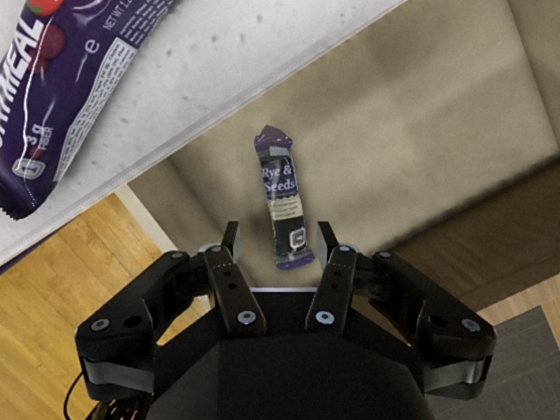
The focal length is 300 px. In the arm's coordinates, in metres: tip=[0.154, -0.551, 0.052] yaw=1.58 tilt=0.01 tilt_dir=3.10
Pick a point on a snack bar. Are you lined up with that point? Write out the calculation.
Snack bar: pixel (289, 233)
Going straight down, the gripper lands at: (275, 188)
Error right in the image ≈ 0.014 m
Error up in the image ≈ -0.049 m
Image right, in the arm's axes = (cos(yaw), sin(yaw)) = (cos(1.58), sin(1.58)) = (-0.009, 1.000)
Image up, in the arm's axes = (-sin(yaw), cos(yaw)) = (-1.000, -0.009)
Move = error right × image right + error up × image up = 0.014 × (-0.009, 1.000) + (-0.049) × (-1.000, -0.009) = (0.049, 0.014) m
New position = tip + move = (0.154, -0.551) + (0.049, 0.014) = (0.203, -0.537) m
Length of the move = √(0.049² + 0.014²) = 0.051 m
Lined up (within 0.02 m)? 0.051 ≥ 0.02, so no
